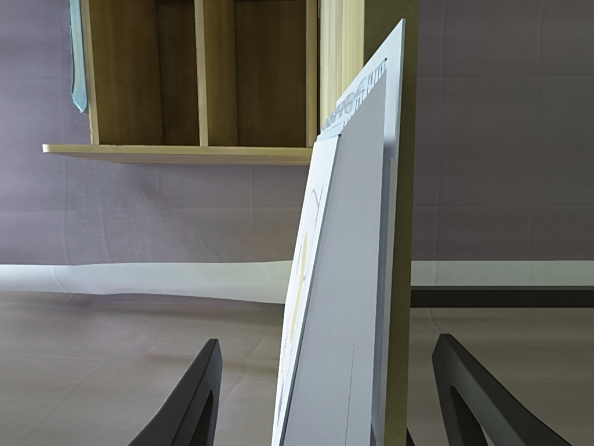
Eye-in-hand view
### Please tell me the depth of the light blue album at <77, 39> as seen from the camera.
1) 19.9 inches 2) 9.2 inches 3) 93.5 inches 4) 43.2 inches
1

### Tell me the distance between the camera and the spot at <475, 407>.
1) 7.5 inches 2) 3.8 inches
2

### what is distance of the white album at <334, 390> to the camera
1) 7.3 inches 2) 3.1 inches 3) 4.8 inches 4) 2.0 inches
3

### Check which of the spot at <185, 93> and the spot at <91, 129> is farther from the camera.
1) the spot at <185, 93> 2) the spot at <91, 129>
1

### I wonder if the spot at <398, 222> is further away from the camera than the spot at <253, 41>.
1) Yes 2) No
2

### Nearer to camera: the spot at <79, 38>, or the spot at <408, 172>?
1) the spot at <79, 38> 2) the spot at <408, 172>
2

### I'd like to know the distance between the white album at <334, 390> and the spot at <253, 41>.
1) 29.8 inches 2) 63.0 inches
1

### Quick check: how far is the spot at <398, 222> from the light blue album at <77, 39>?
1) 30.6 inches 2) 21.5 inches 3) 15.1 inches
2

